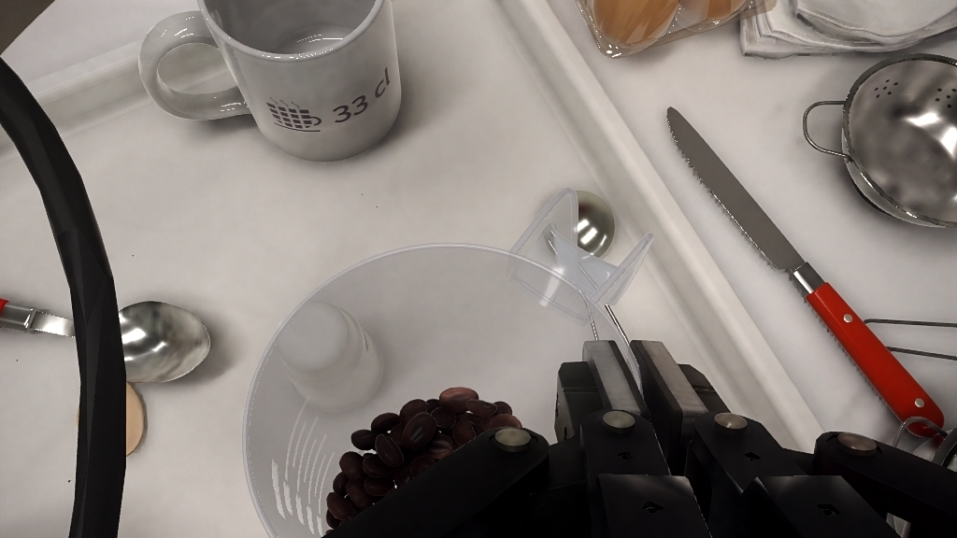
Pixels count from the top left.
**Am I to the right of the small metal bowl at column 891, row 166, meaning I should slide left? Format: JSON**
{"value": false}

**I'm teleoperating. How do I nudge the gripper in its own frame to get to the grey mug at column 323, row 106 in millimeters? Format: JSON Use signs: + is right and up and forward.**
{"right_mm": -99, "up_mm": 46, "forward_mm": 195}

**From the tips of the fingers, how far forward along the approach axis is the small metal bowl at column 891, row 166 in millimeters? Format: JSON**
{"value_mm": 244}

